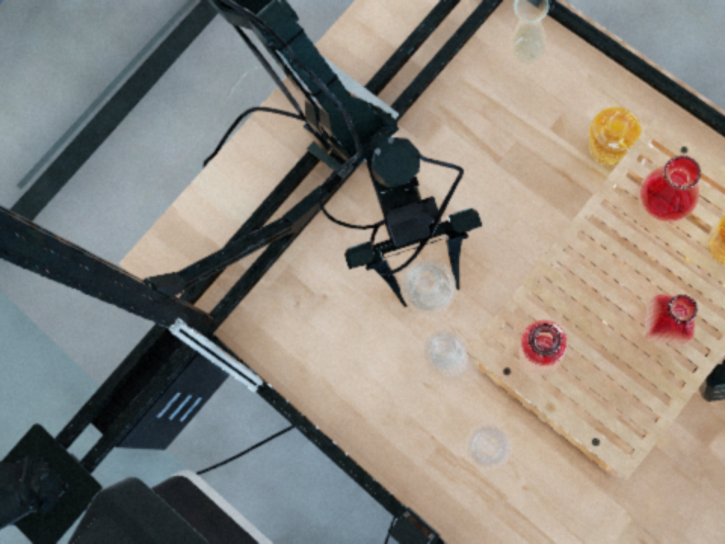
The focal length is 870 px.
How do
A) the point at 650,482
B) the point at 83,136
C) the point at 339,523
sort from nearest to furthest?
the point at 650,482 → the point at 339,523 → the point at 83,136

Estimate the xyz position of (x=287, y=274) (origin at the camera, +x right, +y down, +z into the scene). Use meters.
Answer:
(-0.115, 0.003, 1.347)

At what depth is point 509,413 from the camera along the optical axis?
1.25 metres

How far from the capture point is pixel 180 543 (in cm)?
21.5

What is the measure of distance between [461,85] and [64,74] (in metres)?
1.39

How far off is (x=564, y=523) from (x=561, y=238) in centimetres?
40.4

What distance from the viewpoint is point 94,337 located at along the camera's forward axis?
217.9 centimetres

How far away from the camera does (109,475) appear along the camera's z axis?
6.878 ft

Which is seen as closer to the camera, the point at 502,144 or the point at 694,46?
the point at 502,144

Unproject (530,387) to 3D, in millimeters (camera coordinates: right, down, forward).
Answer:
(212, 145, 1087)

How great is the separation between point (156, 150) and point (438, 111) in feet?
3.65

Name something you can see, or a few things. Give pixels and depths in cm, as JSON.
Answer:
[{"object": "clear wide vase", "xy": [425, 293], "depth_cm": 111.1}, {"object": "red square vase", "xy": [669, 321], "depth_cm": 99.9}, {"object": "wooden slatted shelf", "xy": [600, 452], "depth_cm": 105.7}, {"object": "transparent vase", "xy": [532, 49], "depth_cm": 130.4}]

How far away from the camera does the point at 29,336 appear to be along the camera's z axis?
2.21 m

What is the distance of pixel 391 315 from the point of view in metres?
1.31

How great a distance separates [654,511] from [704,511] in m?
0.07

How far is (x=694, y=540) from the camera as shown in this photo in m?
1.17

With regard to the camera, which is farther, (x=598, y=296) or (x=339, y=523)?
(x=339, y=523)

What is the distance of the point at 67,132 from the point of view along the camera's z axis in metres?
2.31
